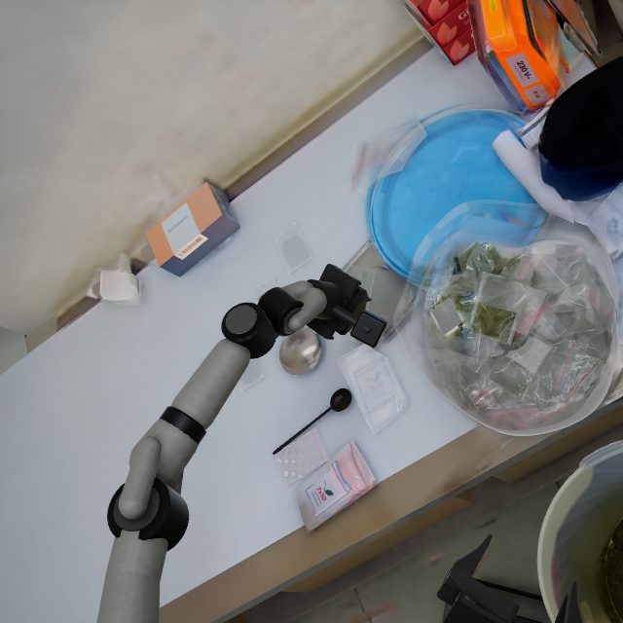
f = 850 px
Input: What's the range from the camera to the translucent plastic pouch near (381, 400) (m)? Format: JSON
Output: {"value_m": 1.44}
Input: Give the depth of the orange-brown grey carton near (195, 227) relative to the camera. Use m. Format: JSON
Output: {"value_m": 1.71}
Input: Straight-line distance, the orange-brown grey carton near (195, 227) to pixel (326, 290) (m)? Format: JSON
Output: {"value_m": 0.54}
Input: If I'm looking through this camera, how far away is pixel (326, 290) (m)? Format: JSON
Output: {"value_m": 1.25}
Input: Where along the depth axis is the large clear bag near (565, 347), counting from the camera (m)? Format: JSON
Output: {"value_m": 1.15}
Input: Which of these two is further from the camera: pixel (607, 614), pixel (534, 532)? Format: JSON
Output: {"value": "pixel (534, 532)"}
